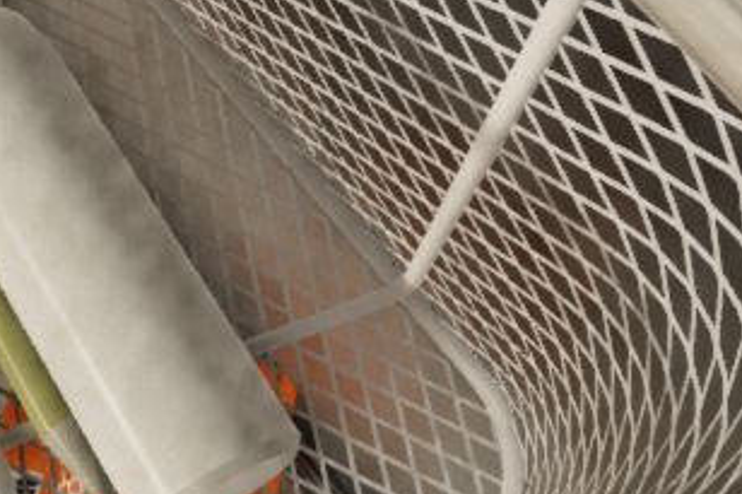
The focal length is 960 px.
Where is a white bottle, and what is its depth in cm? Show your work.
Position in the image: (114, 247)
Edges: (10, 303), (161, 217)
Size in the image = sqrt((161 - 10)^2 + (303 - 217)^2) = 174 px
Real size ≈ 2.5 cm
Distance from the camera = focal length * real size / size in the image = 960 * 2.5 / 174 = 13.8 cm
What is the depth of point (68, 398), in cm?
13.1
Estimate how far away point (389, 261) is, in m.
0.155
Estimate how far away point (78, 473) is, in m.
0.140
